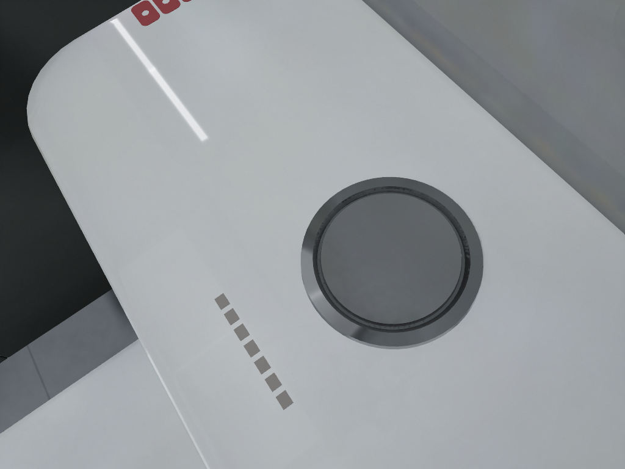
the flush button @ (392, 249) range from camera (centimetres) = 17.1
further back: pixel (346, 427) or pixel (154, 153) = pixel (154, 153)
farthest of pixel (376, 381) and pixel (24, 436) = pixel (24, 436)
distance between the flush button @ (392, 249) and pixel (376, 381) (centimetres) = 4.6
camera proximity pixel (53, 295) vs pixel (559, 268) = pixel (559, 268)
sensor-to-pixel (184, 6) distance (centimetres) = 23.8
3D distance between pixel (154, 153) and pixel (24, 436) (centimetres) = 43.8
3D distance between pixel (53, 295) and pixel (559, 268) (centimetres) = 61.7
